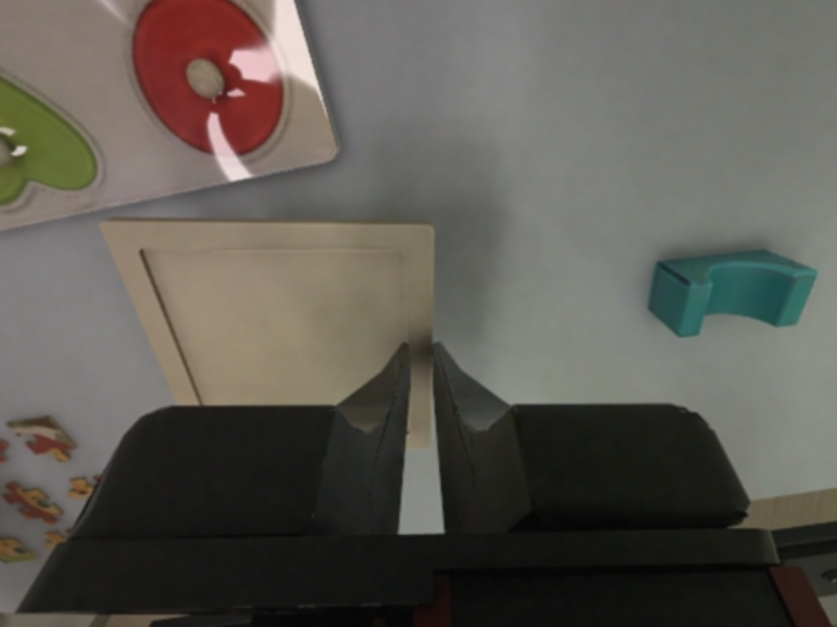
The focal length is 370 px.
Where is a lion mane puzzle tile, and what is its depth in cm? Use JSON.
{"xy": [45, 436], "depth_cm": 25.0}
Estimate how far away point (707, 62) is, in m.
0.162
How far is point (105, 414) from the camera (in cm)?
24.6
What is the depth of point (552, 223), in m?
0.193
